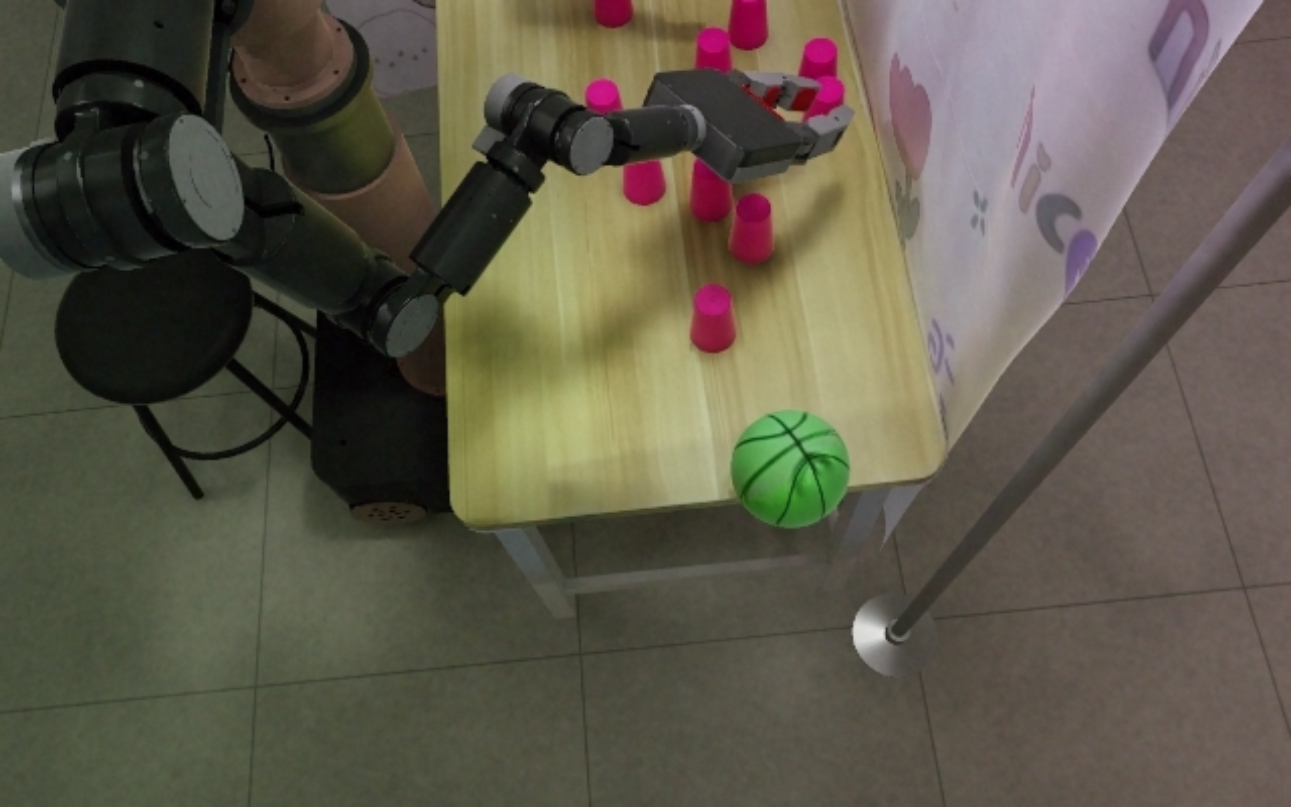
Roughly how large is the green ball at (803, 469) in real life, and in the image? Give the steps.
Physical span ≈ 12.9 cm
Edges: (730, 469), (849, 469)
Span in the image = 849 - 730 = 119 px
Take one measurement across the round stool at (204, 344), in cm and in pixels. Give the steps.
Physical span ≈ 30.4 cm
Edges: (137, 413), (256, 292)
Span in the image = √((256 - 137)² + (413 - 292)²) = 170 px
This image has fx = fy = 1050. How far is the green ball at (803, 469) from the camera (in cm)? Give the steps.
Distance = focal length × physical span / span in the image = 1050 × 12.9 / 119 = 113.8 cm
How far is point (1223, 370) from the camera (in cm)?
204.0
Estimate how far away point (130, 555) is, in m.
2.03
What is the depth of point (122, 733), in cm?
190.0
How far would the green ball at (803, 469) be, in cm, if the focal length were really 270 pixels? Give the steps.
Distance = focal length × physical span / span in the image = 270 × 12.9 / 119 = 29.3 cm
